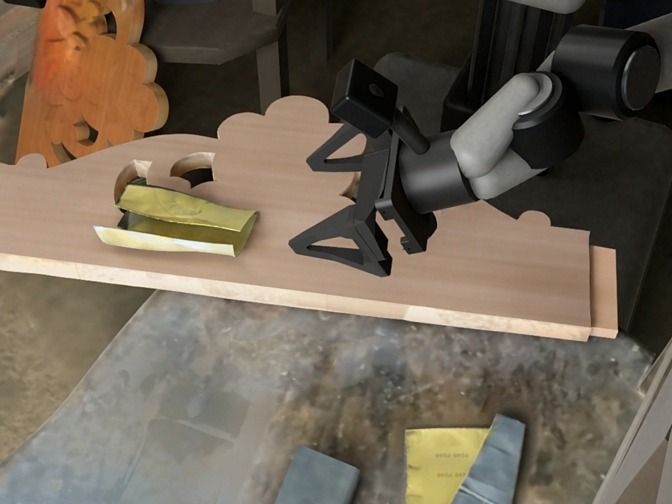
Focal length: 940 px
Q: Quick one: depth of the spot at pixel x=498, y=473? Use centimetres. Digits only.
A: 70.5
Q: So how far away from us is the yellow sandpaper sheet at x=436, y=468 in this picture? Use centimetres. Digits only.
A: 71.1
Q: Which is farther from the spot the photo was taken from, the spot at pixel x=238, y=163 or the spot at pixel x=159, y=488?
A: spot at pixel x=238, y=163
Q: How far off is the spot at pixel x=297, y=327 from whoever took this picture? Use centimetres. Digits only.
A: 79.7
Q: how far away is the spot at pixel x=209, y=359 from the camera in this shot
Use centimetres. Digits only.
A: 77.7
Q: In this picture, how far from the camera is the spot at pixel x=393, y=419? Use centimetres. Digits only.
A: 74.0
